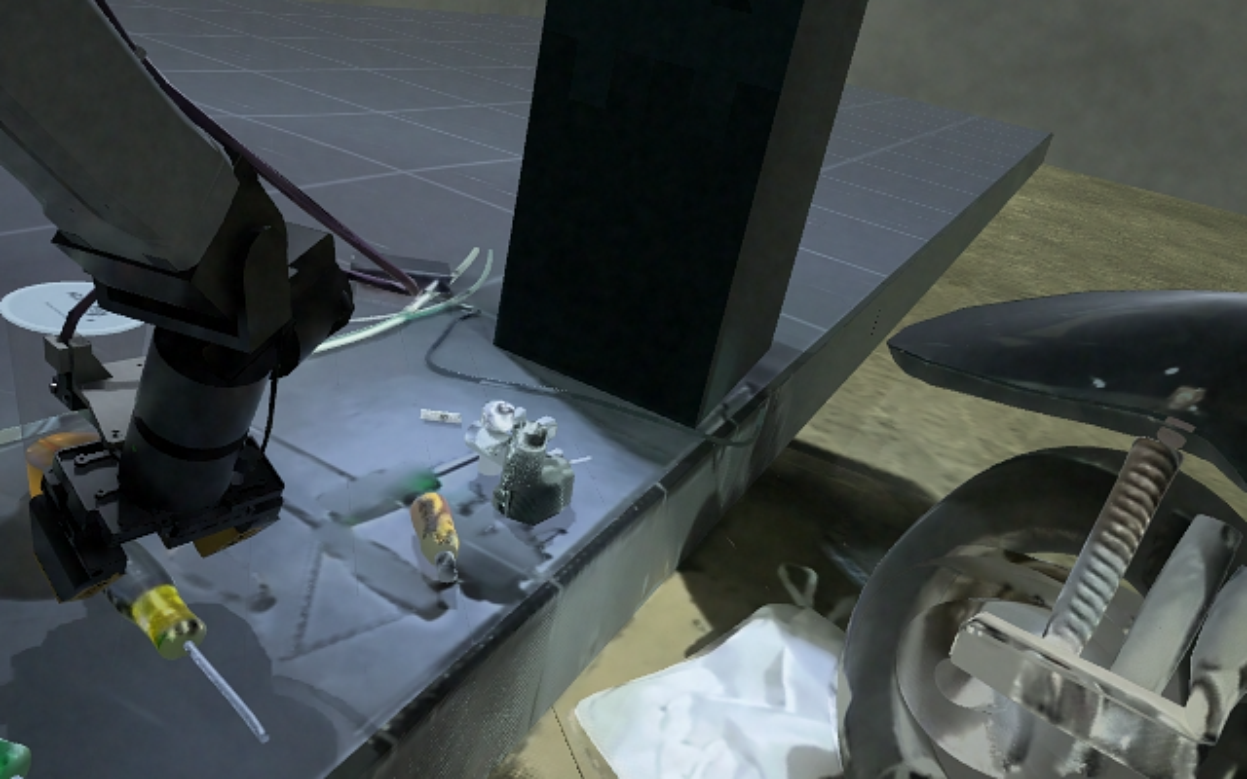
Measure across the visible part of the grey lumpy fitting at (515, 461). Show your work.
True span ≈ 10.1 cm
Edge pixels: (463, 436), (572, 488)
Apparent span = sqrt((572 - 463)^2 + (488 - 436)^2) = 121 px
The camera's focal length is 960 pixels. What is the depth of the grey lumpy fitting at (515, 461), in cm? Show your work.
Depth = focal length * true span / apparent span = 960 * 10.1 / 121 = 80.1 cm
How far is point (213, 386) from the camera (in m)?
0.45
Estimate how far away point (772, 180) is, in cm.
92.0
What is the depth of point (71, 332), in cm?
53.6
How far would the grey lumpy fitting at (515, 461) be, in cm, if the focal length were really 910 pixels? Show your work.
Depth = focal length * true span / apparent span = 910 * 10.1 / 121 = 76.0 cm
